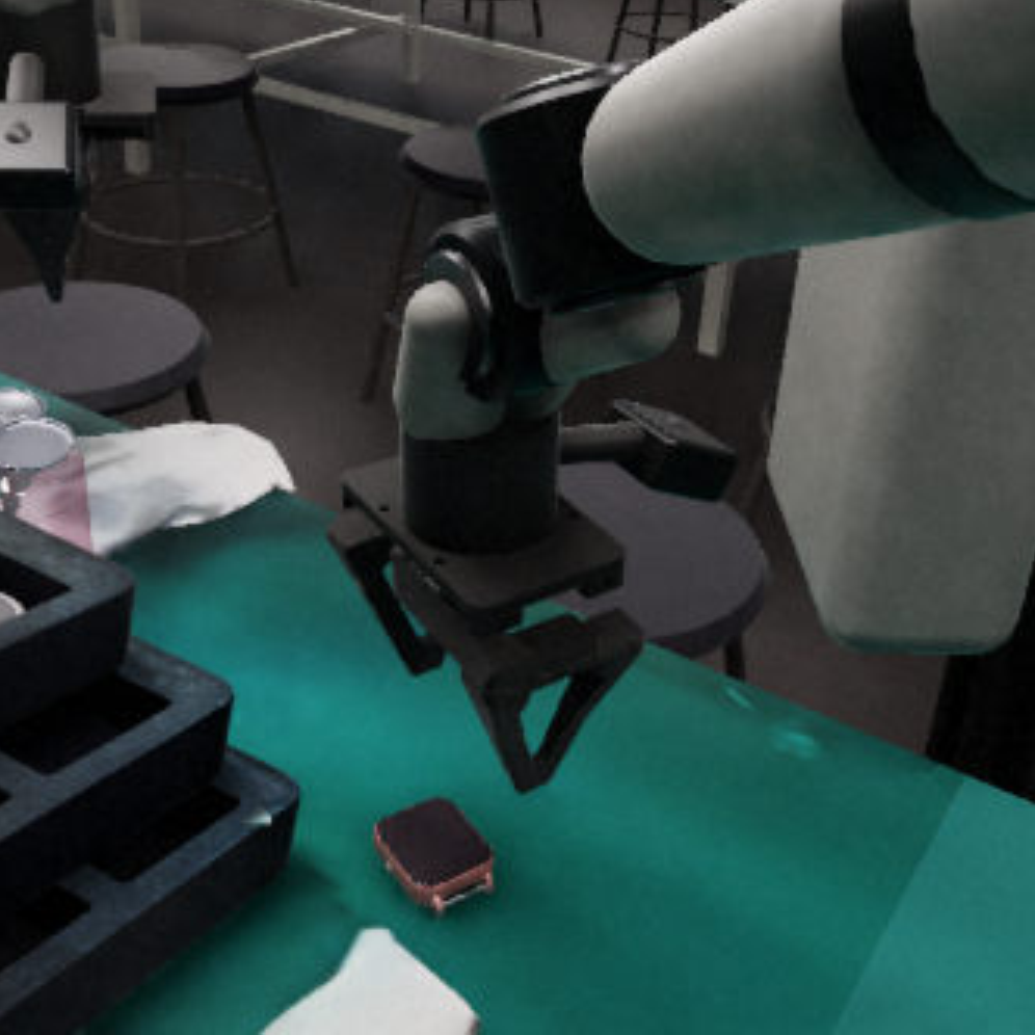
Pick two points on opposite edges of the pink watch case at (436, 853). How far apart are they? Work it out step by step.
True size ≈ 4.0 cm
Edges: (394, 875), (479, 833)
Size in the image = √((479 − 394)² + (875 − 833)²) = 95 px
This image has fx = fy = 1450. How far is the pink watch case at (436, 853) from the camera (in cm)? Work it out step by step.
Depth = focal length × true size / size in the image = 1450 × 4.0 / 95 = 61.1 cm
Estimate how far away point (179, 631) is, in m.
0.74
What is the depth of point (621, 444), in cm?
55.2
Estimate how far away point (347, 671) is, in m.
0.72
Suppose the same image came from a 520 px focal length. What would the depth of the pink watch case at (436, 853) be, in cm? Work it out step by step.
Depth = focal length × true size / size in the image = 520 × 4.0 / 95 = 21.9 cm
